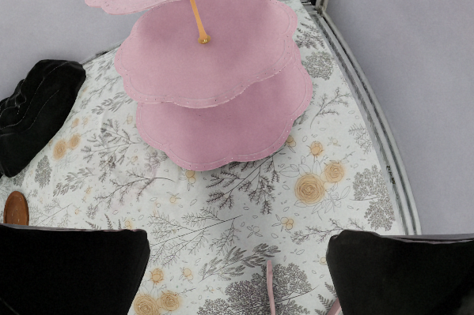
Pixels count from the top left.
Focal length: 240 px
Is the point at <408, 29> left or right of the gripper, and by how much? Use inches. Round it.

9 in right, approximately.

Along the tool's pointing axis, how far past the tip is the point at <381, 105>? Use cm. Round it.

Still 32 cm.

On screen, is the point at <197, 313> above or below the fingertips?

The point at <197, 313> appears below the fingertips in the frame.

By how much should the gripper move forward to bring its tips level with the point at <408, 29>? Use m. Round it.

0.23 m forward.

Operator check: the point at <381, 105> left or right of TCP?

Right, judging by the image.

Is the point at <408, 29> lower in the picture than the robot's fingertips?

No.

